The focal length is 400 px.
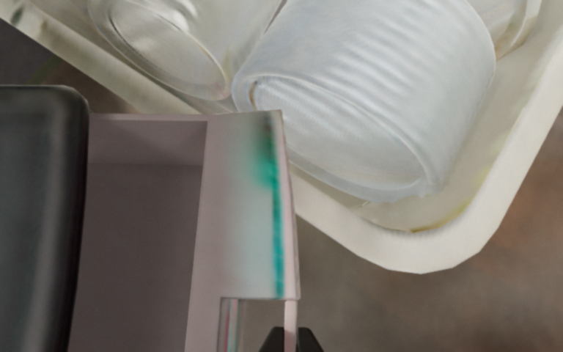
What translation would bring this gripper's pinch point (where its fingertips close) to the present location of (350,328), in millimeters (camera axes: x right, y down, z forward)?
(43, 54, 154)

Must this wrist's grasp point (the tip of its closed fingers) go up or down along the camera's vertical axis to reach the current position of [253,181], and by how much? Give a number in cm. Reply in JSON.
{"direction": "up", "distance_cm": 4.3}

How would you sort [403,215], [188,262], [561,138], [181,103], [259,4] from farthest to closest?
[561,138]
[259,4]
[403,215]
[181,103]
[188,262]

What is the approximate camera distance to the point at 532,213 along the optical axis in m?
0.28

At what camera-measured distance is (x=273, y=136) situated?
114mm

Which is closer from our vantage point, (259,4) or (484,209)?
(484,209)

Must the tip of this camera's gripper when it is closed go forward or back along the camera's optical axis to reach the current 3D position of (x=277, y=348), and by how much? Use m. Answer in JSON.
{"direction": "back", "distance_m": 0.017}

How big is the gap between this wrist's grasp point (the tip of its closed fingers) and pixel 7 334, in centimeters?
6.9

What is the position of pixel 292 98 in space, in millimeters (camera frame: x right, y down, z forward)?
(5, -39, 200)

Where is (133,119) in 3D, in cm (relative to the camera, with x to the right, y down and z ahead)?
(-4.4, -1.7, 11.9)

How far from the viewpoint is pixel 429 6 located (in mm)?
175

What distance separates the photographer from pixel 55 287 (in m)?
0.10

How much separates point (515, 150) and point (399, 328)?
0.14 metres

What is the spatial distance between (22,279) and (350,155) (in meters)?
0.17

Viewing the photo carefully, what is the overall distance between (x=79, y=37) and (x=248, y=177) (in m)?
0.14

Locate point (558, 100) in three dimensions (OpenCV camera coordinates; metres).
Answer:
(0.124, -0.034, 0.179)

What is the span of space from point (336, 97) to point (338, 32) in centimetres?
2.8

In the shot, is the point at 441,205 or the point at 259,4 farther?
the point at 259,4

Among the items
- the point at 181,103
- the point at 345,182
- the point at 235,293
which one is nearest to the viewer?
the point at 235,293

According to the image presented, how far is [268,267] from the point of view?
104 mm

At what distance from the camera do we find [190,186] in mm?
158

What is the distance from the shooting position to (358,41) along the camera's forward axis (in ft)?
0.55

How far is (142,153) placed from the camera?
149mm

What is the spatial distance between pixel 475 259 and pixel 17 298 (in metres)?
0.26

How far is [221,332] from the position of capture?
0.335 ft

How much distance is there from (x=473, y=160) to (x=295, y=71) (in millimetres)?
94

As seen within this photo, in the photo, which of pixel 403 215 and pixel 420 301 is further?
pixel 420 301
